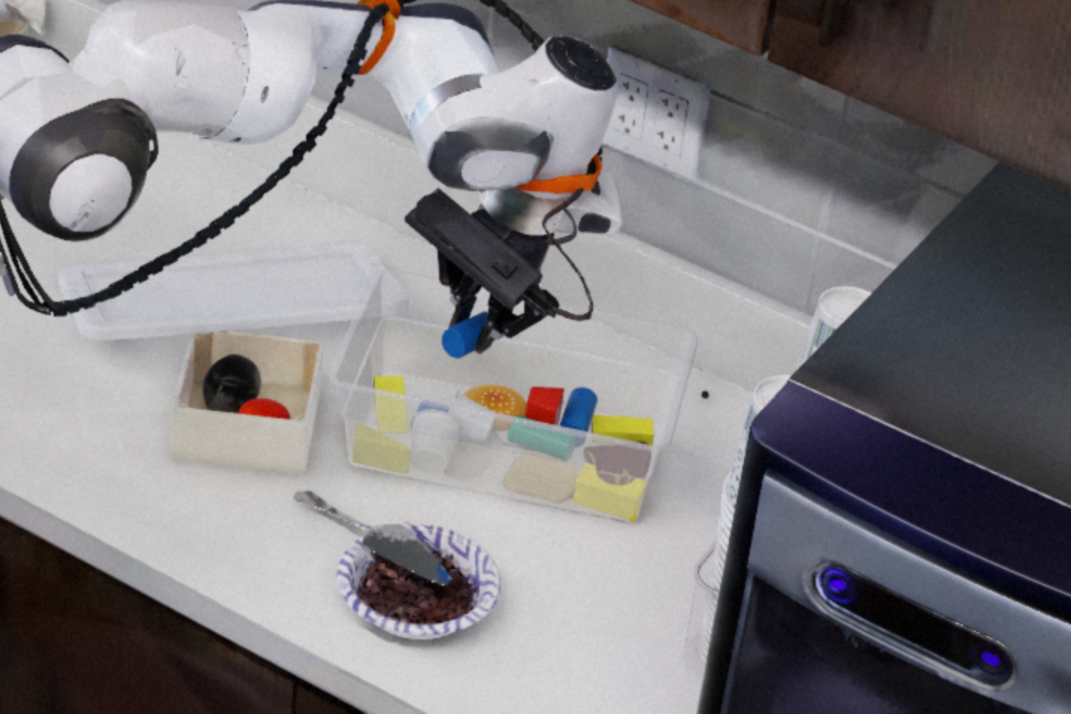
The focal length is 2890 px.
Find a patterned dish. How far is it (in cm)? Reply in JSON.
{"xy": [438, 607], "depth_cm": 264.4}
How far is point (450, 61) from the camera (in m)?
2.506
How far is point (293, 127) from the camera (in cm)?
317.2
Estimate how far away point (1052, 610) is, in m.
2.115
